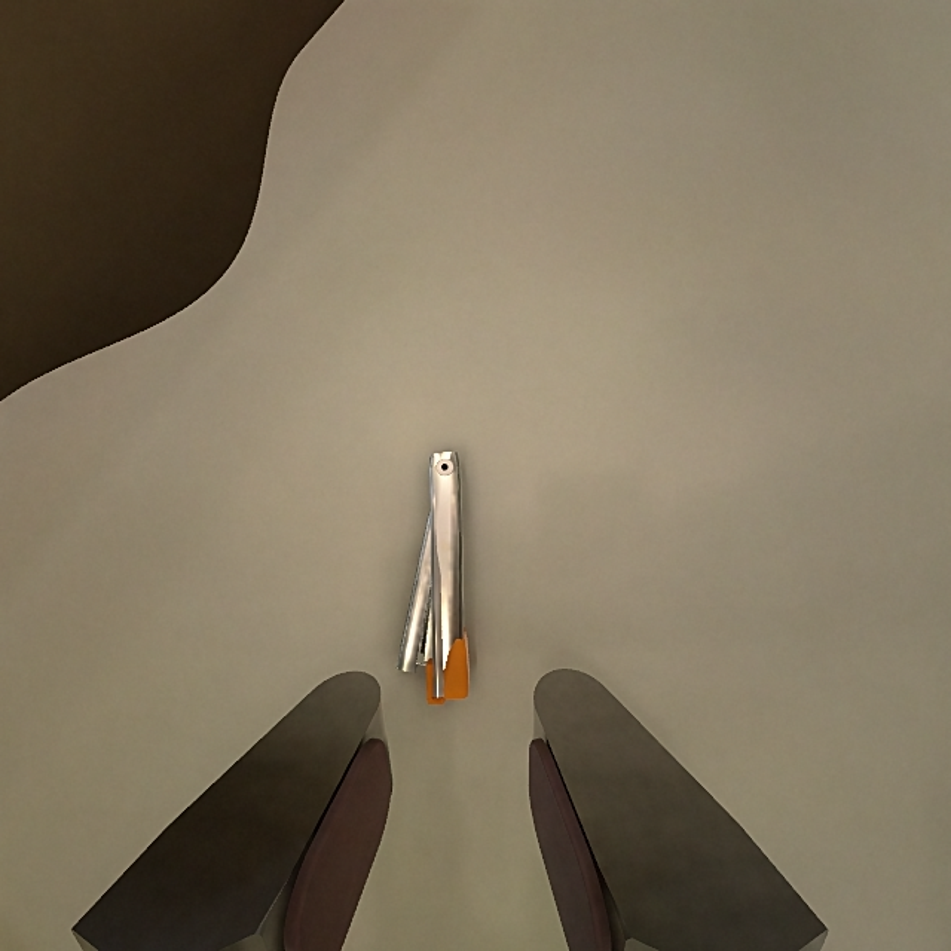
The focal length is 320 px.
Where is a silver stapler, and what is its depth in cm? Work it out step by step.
Location: (446, 529)
Edge pixels: (433, 454), (433, 703)
Span in pixels = 703 - 454 = 249 px
Physical span ≈ 9.7 cm
Distance = focal length * physical span / span in pixels = 320 * 9.7 / 249 = 12.5 cm
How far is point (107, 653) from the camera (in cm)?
13.9
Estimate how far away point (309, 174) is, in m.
0.163
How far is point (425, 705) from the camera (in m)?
0.136
